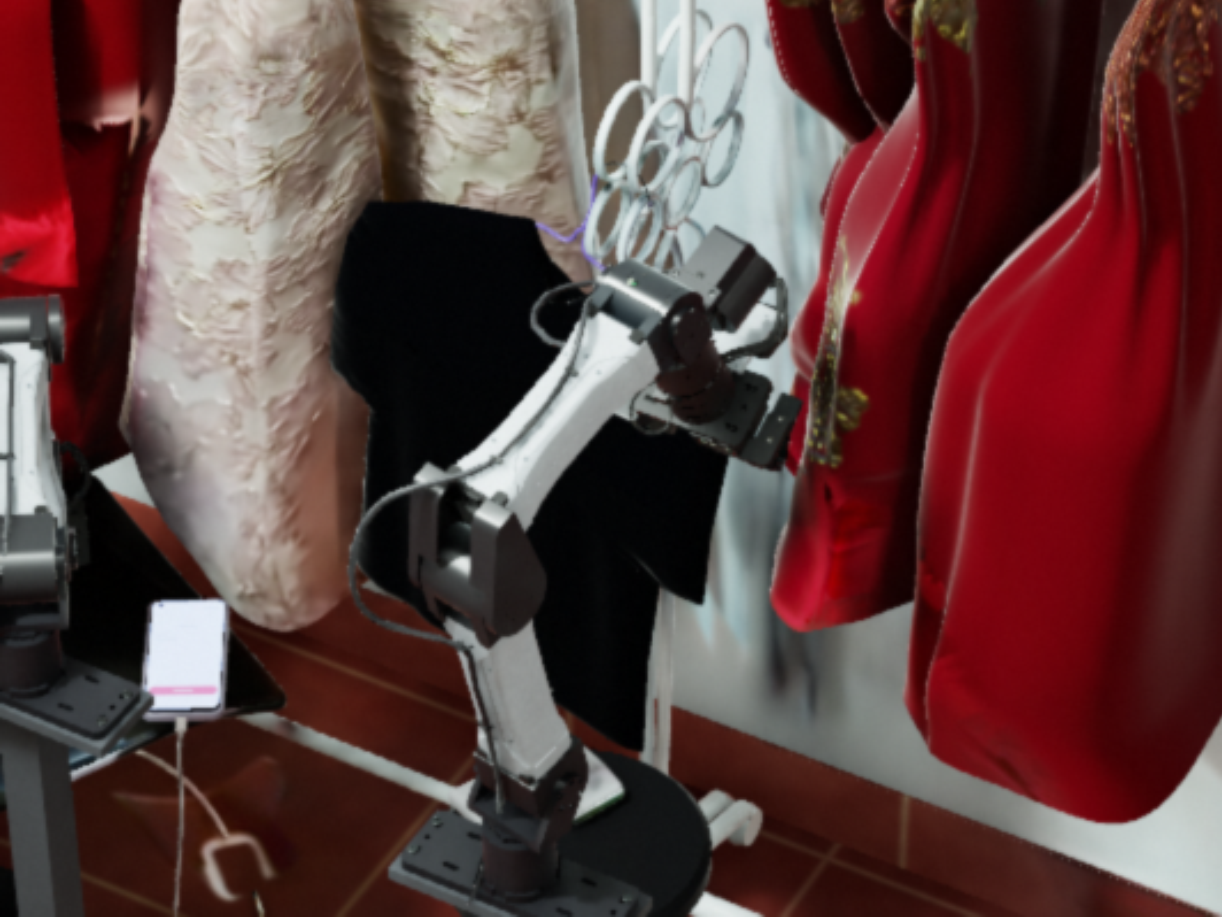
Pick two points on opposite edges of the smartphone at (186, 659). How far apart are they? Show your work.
Real size ~ 7.8 cm
Endpoints: (145, 659), (227, 659)
Apparent size = 227 - 145 = 82 px
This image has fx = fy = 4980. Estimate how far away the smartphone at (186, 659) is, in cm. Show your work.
Distance = focal length * real size / apparent size = 4980 * 7.8 / 82 = 473.7 cm
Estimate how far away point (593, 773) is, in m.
4.583
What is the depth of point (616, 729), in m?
4.672
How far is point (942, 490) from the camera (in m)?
4.097
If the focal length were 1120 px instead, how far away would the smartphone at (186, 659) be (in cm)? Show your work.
Distance = focal length * real size / apparent size = 1120 * 7.8 / 82 = 106.5 cm
